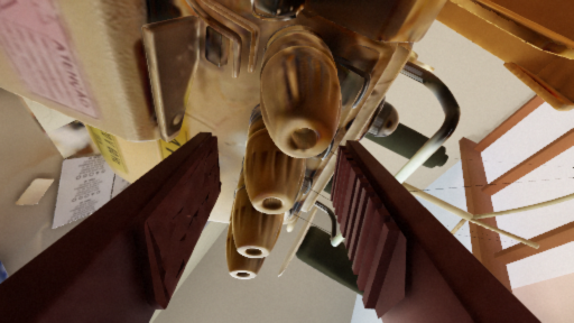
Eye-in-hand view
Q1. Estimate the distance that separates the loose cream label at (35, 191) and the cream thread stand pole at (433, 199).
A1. 57.2 centimetres

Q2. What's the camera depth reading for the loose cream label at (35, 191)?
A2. 19.0 centimetres

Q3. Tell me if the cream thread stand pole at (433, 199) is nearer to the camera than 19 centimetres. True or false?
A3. False

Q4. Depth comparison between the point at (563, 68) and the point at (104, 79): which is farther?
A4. The point at (104, 79)

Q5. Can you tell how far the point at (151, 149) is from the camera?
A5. 15.8 centimetres

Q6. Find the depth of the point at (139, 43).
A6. 9.6 centimetres

